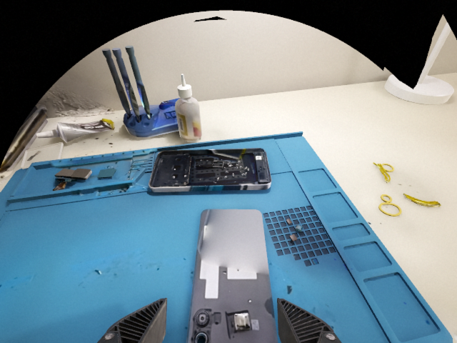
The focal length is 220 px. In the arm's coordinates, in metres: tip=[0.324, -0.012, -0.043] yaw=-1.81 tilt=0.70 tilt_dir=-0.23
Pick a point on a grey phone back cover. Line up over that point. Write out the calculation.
Grey phone back cover: at (227, 311)
Where the gripper would land: (229, 308)
Offset right in the image ≈ -0.001 m
Offset up in the image ≈ -0.002 m
Image right, in the arm's axes = (cos(yaw), sin(yaw)) = (cos(-1.81), sin(-1.81)) = (-0.237, -0.972)
Image up, in the arm's axes = (-sin(yaw), cos(yaw)) = (0.972, -0.237)
Move = offset right × image right + offset up × image up = -0.001 × (-0.237, -0.972) + (-0.002) × (0.972, -0.237) = (-0.002, 0.001) m
New position = tip + move = (0.324, -0.012) + (-0.002, 0.001) = (0.322, -0.011) m
Length of the move = √((-0.002)² + 0.001²) = 0.002 m
Already lined up (within 0.02 m)? 0.002 < 0.02, so yes
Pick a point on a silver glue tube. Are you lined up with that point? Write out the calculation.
Silver glue tube: at (71, 134)
Where the gripper would land: (229, 308)
Offset right in the image ≈ -0.255 m
Offset up in the image ≈ 0.239 m
Image right, in the arm's axes = (cos(yaw), sin(yaw)) = (cos(-1.81), sin(-1.81)) = (-0.237, -0.972)
Image up, in the arm's axes = (-sin(yaw), cos(yaw)) = (0.972, -0.237)
Move = offset right × image right + offset up × image up = -0.255 × (-0.237, -0.972) + 0.239 × (0.972, -0.237) = (0.293, 0.191) m
New position = tip + move = (0.324, -0.012) + (0.293, 0.191) = (0.617, 0.179) m
Length of the move = √(0.293² + 0.191²) = 0.350 m
Lined up (within 0.02 m)? 0.350 ≥ 0.02, so no
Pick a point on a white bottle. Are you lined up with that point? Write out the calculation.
White bottle: at (189, 123)
Where the gripper would land: (229, 308)
Offset right in the image ≈ -0.063 m
Offset up in the image ≈ 0.244 m
Image right, in the arm's axes = (cos(yaw), sin(yaw)) = (cos(-1.81), sin(-1.81)) = (-0.237, -0.972)
Image up, in the arm's axes = (-sin(yaw), cos(yaw)) = (0.972, -0.237)
Move = offset right × image right + offset up × image up = -0.063 × (-0.237, -0.972) + 0.244 × (0.972, -0.237) = (0.252, 0.003) m
New position = tip + move = (0.324, -0.012) + (0.252, 0.003) = (0.576, -0.009) m
Length of the move = √(0.252² + 0.003²) = 0.252 m
Lined up (within 0.02 m)? 0.252 ≥ 0.02, so no
